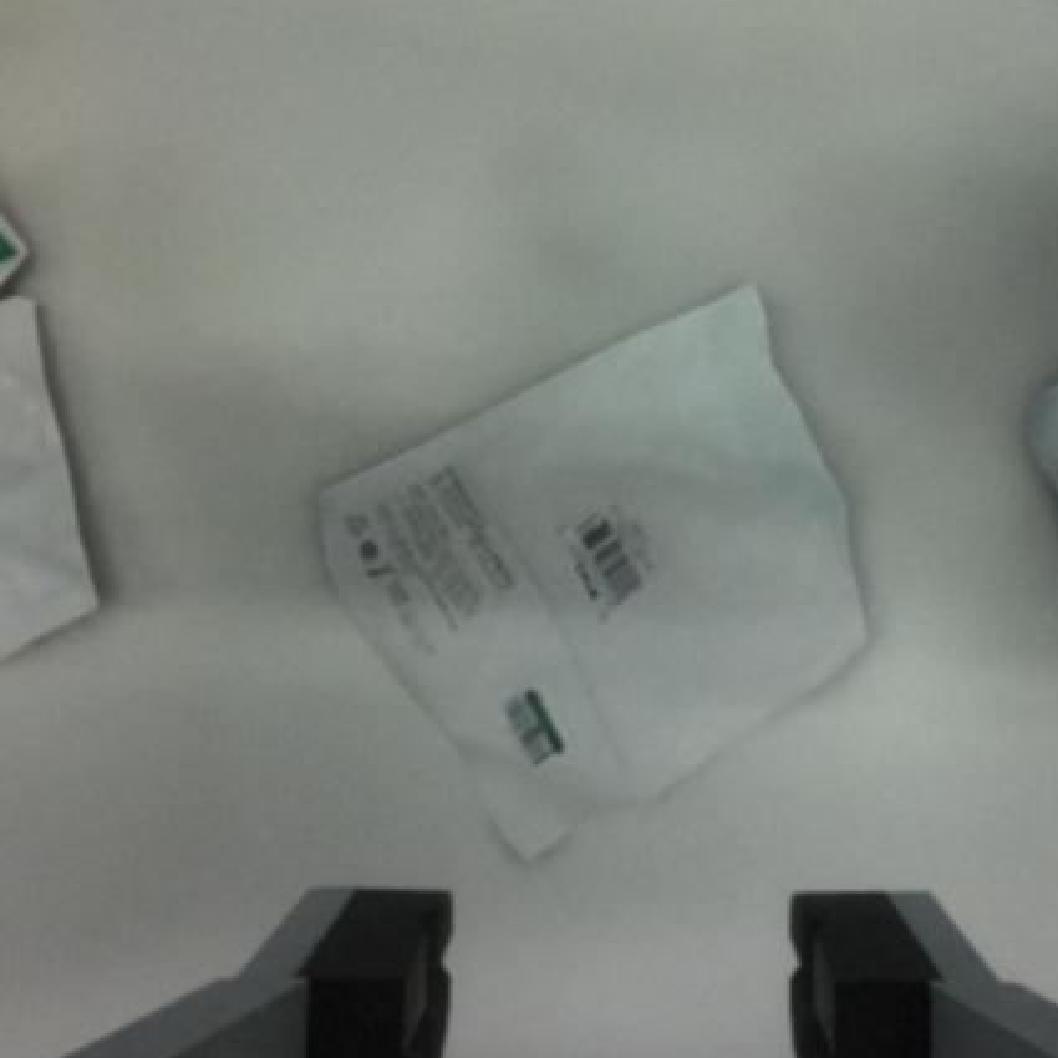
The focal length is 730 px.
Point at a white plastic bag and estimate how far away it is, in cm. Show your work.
Location: (631, 571)
Edges: (403, 687), (831, 473)
Size in the image = sqrt((831 - 403)^2 + (687 - 473)^2) = 479 px
Real size ≈ 18.4 cm
Depth = focal length * real size / size in the image = 730 * 18.4 / 479 = 28.0 cm
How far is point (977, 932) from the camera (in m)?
0.288
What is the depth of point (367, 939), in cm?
6.7
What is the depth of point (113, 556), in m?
0.273
